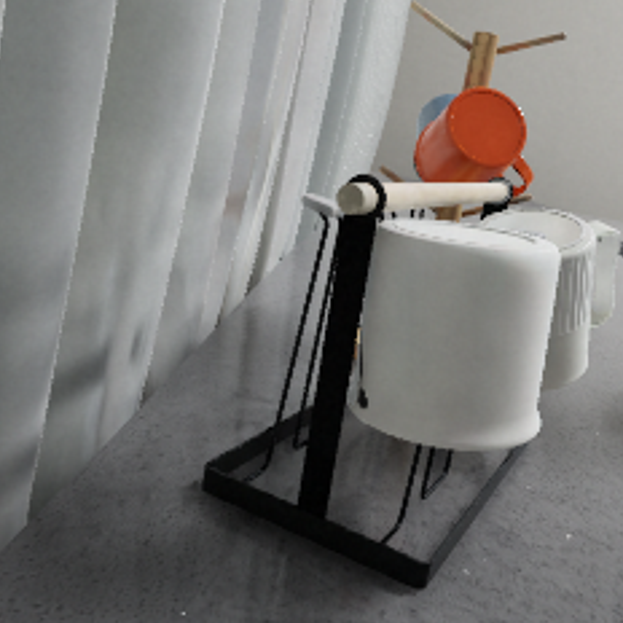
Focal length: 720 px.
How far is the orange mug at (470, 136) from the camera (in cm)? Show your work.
Real span: about 7.8 cm
Opposite edges: (424, 128), (523, 146)
Apparent span = sqrt((523 - 424)^2 + (146 - 128)^2) = 101 px
Depth = focal length * real span / apparent span = 720 * 7.8 / 101 = 55.6 cm
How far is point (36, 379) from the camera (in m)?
0.308
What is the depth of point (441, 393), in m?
0.305
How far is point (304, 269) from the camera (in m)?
0.926
